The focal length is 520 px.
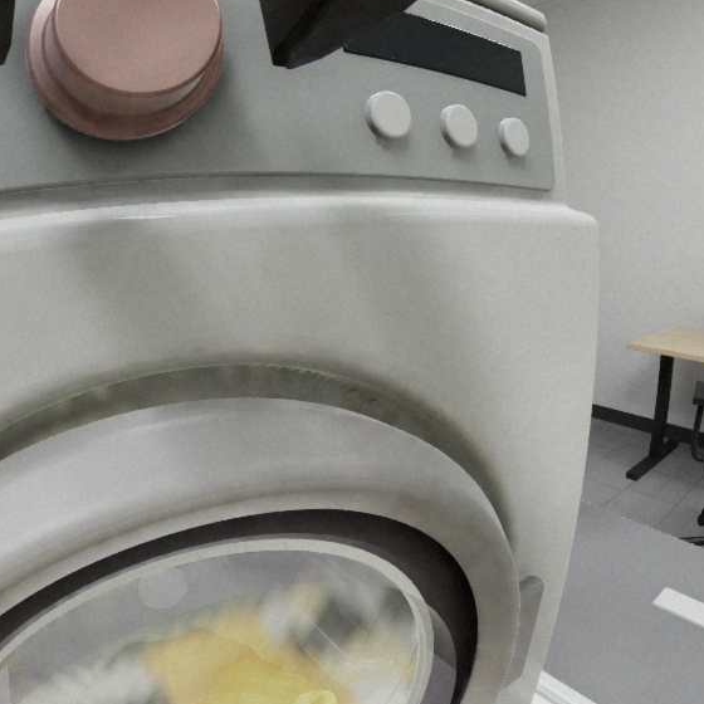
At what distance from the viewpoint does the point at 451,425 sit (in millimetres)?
166

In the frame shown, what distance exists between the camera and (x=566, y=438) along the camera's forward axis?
208 millimetres

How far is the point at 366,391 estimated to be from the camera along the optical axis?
0.167 metres

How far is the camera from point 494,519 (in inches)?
5.96

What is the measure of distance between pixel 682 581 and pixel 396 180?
31.98 inches

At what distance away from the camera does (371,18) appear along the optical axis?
84 millimetres

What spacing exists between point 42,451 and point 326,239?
3.24 inches

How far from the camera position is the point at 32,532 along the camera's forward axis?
0.075m

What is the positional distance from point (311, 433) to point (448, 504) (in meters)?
0.046

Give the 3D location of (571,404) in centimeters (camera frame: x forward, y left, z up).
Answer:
(20.6, -9.4, -2.2)

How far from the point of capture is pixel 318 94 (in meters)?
0.135

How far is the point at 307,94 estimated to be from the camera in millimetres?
133

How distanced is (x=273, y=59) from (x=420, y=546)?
14.2 centimetres

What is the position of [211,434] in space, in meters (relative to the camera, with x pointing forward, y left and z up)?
(0.100, 0.028, -0.017)

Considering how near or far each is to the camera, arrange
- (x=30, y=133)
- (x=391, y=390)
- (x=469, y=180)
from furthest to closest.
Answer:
(x=469, y=180) > (x=391, y=390) > (x=30, y=133)

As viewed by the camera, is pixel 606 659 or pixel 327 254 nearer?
pixel 327 254
